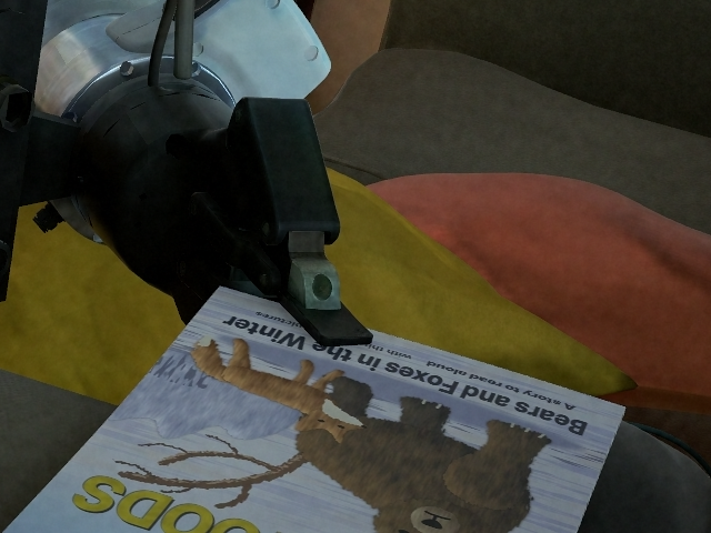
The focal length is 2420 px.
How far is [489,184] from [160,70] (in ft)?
2.64

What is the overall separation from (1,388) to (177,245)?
147 millimetres

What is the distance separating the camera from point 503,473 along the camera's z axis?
2.592 feet

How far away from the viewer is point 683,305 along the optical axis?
163.9cm

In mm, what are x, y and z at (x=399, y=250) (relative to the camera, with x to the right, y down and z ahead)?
(26, -10, 1428)

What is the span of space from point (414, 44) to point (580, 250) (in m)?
1.11

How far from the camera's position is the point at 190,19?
0.96 m

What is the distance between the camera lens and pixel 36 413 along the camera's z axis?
80.2cm

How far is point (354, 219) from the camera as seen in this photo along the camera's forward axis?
142.3 cm

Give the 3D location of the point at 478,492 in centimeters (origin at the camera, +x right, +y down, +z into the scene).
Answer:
(3.9, 7.2, 77.5)

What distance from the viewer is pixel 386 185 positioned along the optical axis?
1.86 meters

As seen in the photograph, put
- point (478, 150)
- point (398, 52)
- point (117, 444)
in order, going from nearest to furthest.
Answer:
1. point (117, 444)
2. point (478, 150)
3. point (398, 52)

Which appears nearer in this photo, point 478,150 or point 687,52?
point 478,150

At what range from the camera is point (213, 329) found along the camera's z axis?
2.780ft

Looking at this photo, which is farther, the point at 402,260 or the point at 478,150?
the point at 478,150

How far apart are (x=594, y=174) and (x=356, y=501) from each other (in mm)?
1620

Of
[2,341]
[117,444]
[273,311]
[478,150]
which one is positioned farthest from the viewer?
[478,150]

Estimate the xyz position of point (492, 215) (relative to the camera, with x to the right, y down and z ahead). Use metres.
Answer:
(0.096, -0.036, 1.701)

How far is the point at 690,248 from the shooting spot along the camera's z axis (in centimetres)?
169.4

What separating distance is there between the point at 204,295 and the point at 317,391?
0.11 meters

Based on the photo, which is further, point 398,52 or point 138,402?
point 398,52

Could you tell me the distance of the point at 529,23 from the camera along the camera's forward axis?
2.68m

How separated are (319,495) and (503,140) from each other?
1.66 meters
